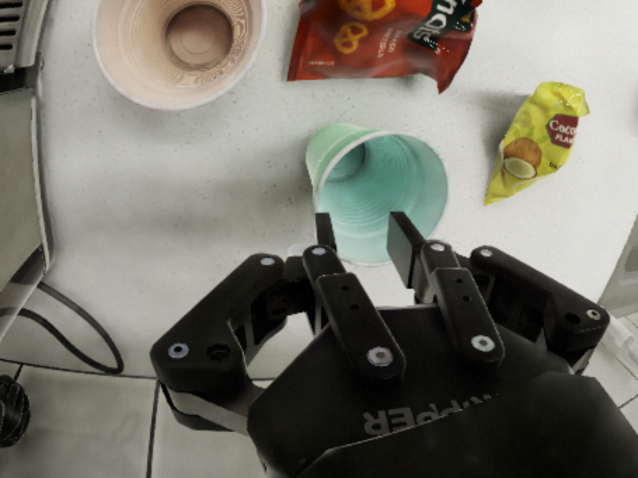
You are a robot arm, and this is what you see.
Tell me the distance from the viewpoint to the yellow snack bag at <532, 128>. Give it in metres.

About 0.299 m

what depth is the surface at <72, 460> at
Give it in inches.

About 10.4 in

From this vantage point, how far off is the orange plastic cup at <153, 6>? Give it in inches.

About 7.3 in

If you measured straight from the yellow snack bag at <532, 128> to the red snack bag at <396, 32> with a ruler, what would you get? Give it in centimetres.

About 17.3 cm

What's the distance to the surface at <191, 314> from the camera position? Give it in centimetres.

About 9.2 cm

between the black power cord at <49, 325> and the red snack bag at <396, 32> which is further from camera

The black power cord

